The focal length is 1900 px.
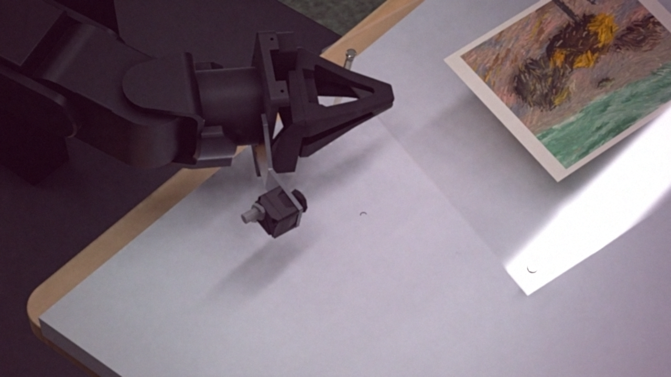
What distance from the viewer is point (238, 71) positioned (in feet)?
4.502

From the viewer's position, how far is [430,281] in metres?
1.368

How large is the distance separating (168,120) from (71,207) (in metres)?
0.646

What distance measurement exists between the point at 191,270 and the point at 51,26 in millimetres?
203

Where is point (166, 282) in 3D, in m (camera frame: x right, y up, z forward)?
(-0.122, -0.068, 1.378)

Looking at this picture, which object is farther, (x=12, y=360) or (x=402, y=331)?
(x=12, y=360)

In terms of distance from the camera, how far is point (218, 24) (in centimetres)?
214.1

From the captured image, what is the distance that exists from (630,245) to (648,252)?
0.014 m

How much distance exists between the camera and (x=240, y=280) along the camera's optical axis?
1376 mm

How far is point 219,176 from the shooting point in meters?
1.448

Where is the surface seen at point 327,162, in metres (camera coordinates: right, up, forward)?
(-0.006, 0.020, 1.453)

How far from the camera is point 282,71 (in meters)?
1.381

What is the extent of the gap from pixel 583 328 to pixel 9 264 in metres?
0.766

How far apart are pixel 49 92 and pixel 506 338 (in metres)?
0.365

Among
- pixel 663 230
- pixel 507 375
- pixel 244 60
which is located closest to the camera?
pixel 507 375

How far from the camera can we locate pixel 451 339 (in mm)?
1331

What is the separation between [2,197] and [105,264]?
0.610 meters

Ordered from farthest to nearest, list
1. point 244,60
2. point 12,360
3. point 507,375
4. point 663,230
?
1. point 244,60
2. point 12,360
3. point 663,230
4. point 507,375

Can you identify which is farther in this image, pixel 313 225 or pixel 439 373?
pixel 313 225

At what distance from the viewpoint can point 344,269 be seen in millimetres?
1379

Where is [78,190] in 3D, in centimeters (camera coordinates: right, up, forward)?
(-26.7, -0.2, 197.7)

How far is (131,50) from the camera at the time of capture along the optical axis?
1.364 metres

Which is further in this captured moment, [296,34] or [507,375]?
[296,34]
